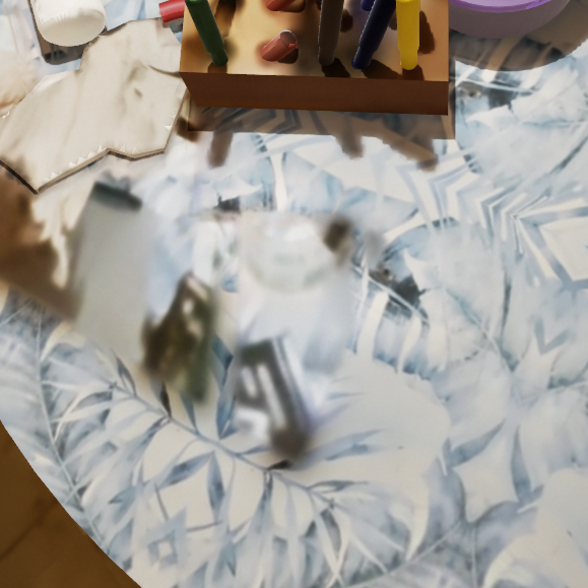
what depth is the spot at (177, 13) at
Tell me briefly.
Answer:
Looks like 83.4 cm.
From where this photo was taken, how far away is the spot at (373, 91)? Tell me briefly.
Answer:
Around 77.6 cm.
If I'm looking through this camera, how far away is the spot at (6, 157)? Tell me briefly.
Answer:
83.8 cm from the camera.
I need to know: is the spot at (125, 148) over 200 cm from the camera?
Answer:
No
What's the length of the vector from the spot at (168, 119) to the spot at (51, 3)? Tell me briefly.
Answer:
roughly 13.5 cm
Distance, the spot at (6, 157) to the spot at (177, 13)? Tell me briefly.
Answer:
My estimate is 18.5 cm.
